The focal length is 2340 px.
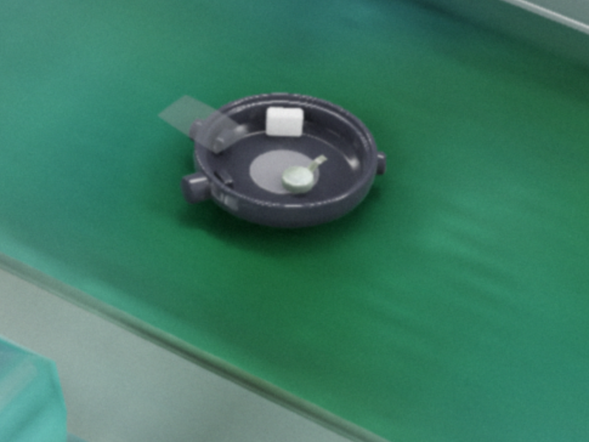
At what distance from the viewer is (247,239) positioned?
566 millimetres

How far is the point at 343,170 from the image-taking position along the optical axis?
58.3 centimetres

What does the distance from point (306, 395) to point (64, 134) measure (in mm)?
109

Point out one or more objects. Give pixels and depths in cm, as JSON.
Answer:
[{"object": "coin motor", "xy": [300, 180], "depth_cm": 57.4}, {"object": "dark round housing", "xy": [278, 135], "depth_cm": 59.1}]

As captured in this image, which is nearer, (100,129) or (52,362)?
(52,362)

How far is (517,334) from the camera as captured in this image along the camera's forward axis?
547mm

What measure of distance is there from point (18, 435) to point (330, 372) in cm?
9.1

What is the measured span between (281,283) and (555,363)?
2.66 inches

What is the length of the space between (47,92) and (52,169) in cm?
3.1

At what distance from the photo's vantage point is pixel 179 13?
0.64 metres

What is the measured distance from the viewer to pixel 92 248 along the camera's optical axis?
22.06 inches

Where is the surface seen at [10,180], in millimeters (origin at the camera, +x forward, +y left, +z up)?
(578, 70, 10)

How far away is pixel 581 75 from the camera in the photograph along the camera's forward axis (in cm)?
62.5

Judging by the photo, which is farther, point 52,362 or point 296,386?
point 296,386

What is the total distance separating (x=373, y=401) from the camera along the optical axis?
52.7cm

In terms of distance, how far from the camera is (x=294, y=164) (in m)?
0.58

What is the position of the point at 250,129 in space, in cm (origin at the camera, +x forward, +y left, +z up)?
(59.2, 1.1, 2.3)
